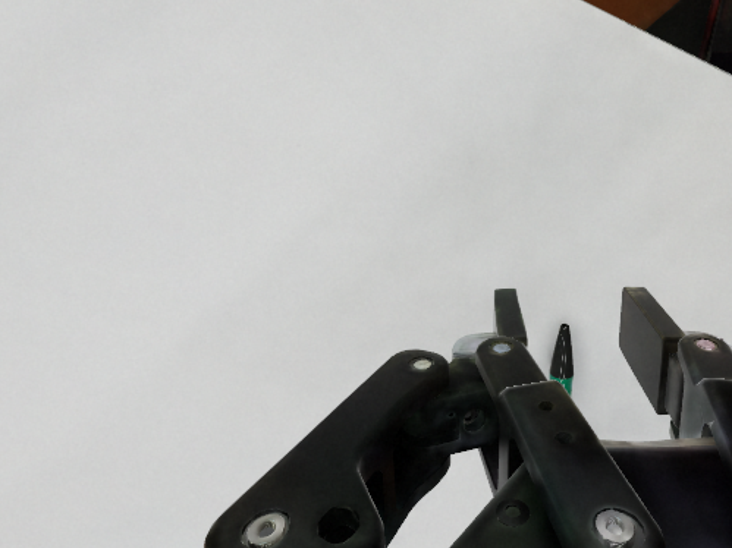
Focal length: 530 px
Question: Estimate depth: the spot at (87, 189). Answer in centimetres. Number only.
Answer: 21.4

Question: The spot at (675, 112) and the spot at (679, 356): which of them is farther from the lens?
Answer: spot at (675, 112)

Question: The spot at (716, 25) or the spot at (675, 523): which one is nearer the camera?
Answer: spot at (675, 523)

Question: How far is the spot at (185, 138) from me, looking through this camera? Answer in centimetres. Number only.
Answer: 20.1

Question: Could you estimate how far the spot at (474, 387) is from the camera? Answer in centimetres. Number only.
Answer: 11.8

